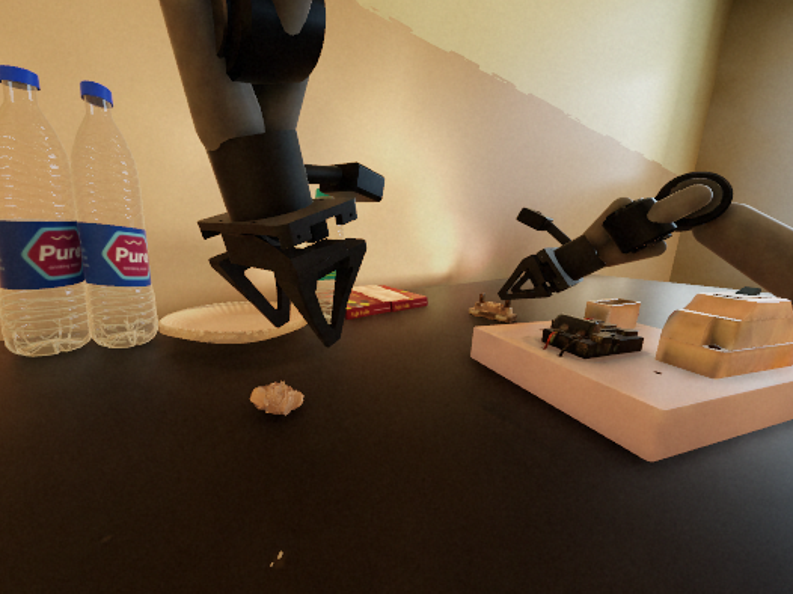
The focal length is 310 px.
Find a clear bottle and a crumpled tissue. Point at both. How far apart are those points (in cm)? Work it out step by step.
Clear bottle: pixel (45, 278), depth: about 33.5 cm
Crumpled tissue: pixel (282, 398), depth: about 24.7 cm
Gap in the image plane: about 29.2 cm
Depth gap = 33.5 - 24.7 = 8.8 cm
Distance = sqrt(gap in the image plane^2 + depth gap^2) = sqrt(29.2^2 + 8.8^2) = 30.5 cm
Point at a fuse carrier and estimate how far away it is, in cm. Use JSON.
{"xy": [490, 306], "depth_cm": 57.4}
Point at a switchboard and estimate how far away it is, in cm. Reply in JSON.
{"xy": [686, 362], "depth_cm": 27.2}
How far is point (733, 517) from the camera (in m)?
0.174
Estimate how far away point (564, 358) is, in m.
0.292
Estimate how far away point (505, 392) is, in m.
0.304
